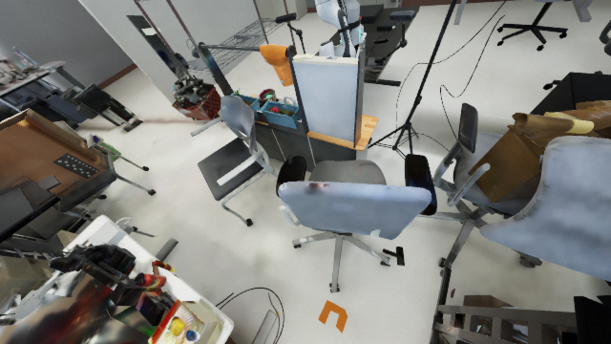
Say the depth of the light stand near <417, 99>. (in centimetres)
114.2
Could you estimate how far the blue rectangular container near <295, 115> is from the camera in centimetres?
113.7
By how much does the camera's distance to the guest chair near <226, 161> exceed its distance to the office chair near <353, 204> in centimetres?
91.4
the depth at the spot at pixel <161, 249> in centimetres?
156.9
I want to know how far the orange cloth near <282, 69> is from the camera. (in centimetres)
98.3
Which is the far one, the spot at pixel <235, 238> or the spot at pixel <372, 309>?
spot at pixel <235, 238>
From the camera, how far is the spot at pixel <488, 141> in centimetres?
102.6
